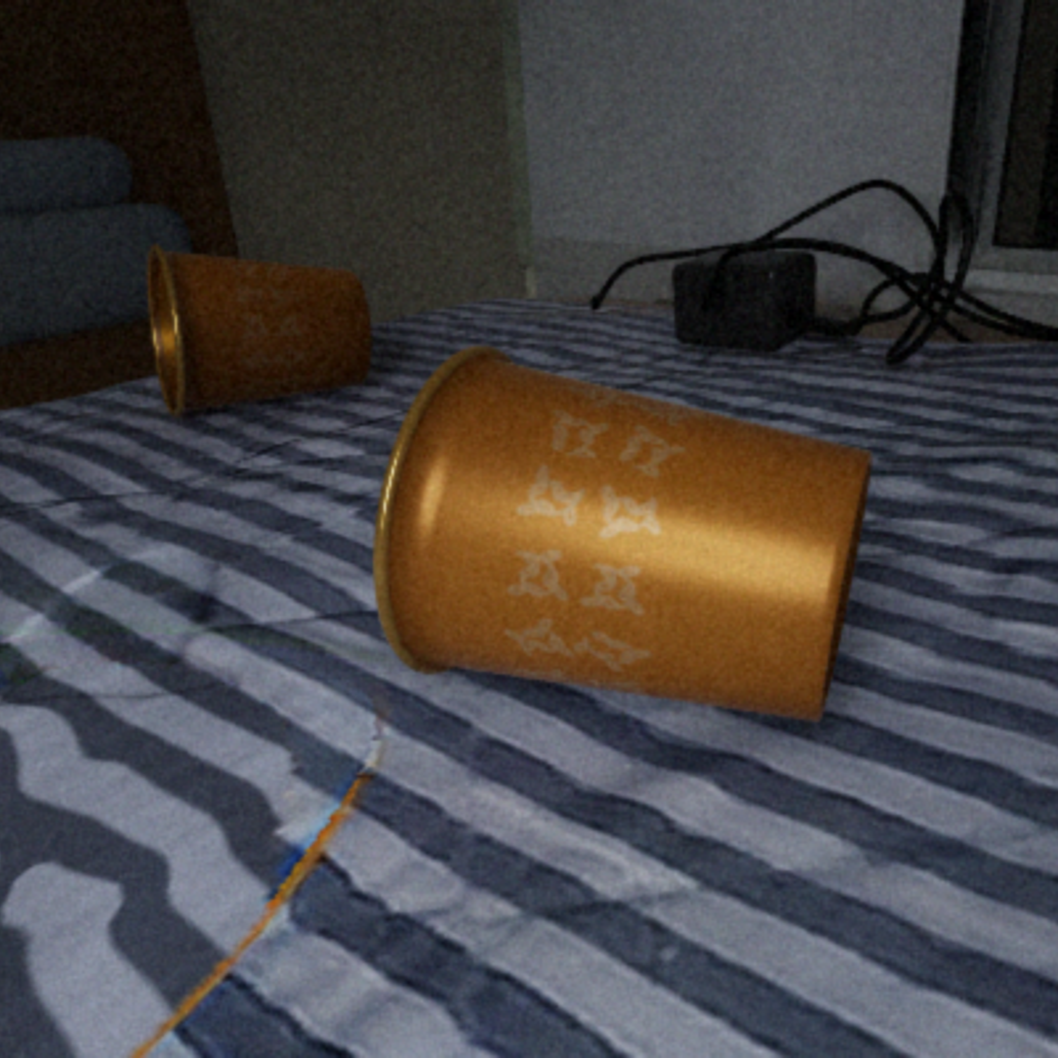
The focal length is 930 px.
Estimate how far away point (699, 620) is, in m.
0.161
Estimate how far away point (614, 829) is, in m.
0.162
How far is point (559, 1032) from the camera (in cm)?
12.3
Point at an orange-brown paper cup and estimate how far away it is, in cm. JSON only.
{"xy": [226, 324], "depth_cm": 37.6}
